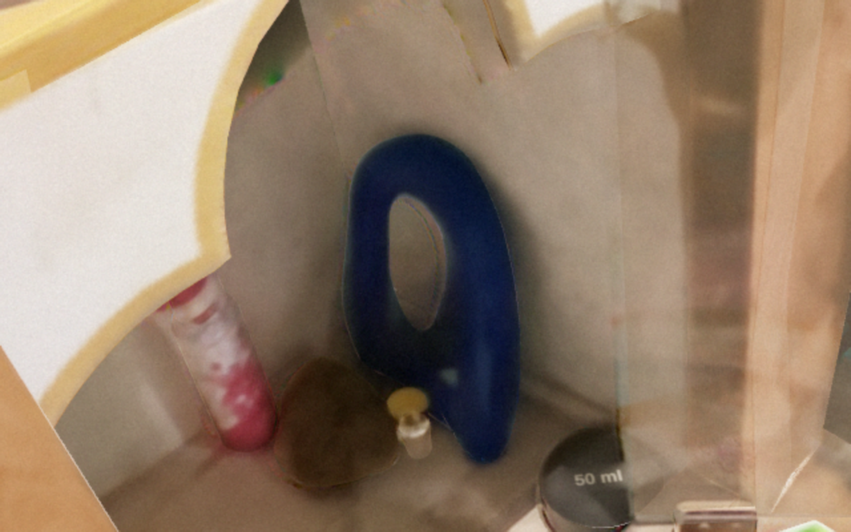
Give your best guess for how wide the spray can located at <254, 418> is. 4.2 cm
